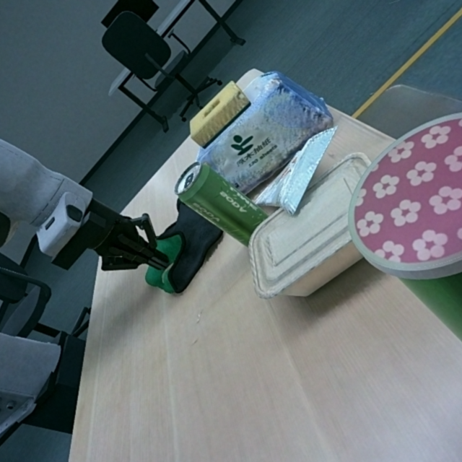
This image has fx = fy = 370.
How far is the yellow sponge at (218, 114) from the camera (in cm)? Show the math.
Actual size ≈ 10.9 cm
Edge pixels: (193, 140), (242, 91)
Apparent size = √((242 - 193)² + (140 - 91)²) = 69 px
Distance from the camera = focal length × actual size / apparent size = 370 × 10.9 / 69 = 58.4 cm
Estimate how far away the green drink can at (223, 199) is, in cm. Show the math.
Actual size ≈ 5.7 cm
Edge pixels: (208, 220), (233, 186)
Apparent size = √((233 - 208)² + (220 - 186)²) = 42 px
Distance from the camera = focal length × actual size / apparent size = 370 × 5.7 / 42 = 50.2 cm
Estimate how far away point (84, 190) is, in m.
0.581
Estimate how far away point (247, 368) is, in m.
0.439
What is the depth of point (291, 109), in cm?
57.8
